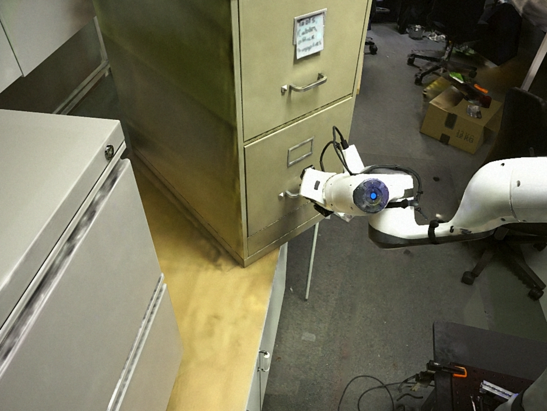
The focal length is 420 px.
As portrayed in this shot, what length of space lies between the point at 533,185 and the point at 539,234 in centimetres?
155.0

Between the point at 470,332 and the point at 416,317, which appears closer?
the point at 470,332

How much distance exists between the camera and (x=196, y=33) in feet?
2.780

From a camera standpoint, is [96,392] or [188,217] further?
[188,217]

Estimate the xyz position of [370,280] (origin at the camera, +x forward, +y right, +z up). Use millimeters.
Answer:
(2295, 526, -404)

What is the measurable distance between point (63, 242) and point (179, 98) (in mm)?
671

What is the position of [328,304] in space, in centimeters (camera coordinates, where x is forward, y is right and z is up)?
(218.3, 28.2, -50.8)

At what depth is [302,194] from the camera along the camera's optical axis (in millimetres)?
939

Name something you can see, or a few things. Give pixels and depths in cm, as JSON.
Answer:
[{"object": "paper note", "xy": [313, 38], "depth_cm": 88.3}]

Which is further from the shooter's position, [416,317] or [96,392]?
[416,317]

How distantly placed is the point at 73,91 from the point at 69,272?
159.5 cm

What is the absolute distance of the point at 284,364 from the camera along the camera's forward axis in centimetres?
195.1

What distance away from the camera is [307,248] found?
2.445 m

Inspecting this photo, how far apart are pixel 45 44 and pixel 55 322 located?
38.41 inches

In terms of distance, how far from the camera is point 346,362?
196.4cm

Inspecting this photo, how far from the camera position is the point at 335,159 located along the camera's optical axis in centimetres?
121.7

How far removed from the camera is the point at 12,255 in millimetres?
396

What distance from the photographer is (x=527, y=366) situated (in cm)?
121.2
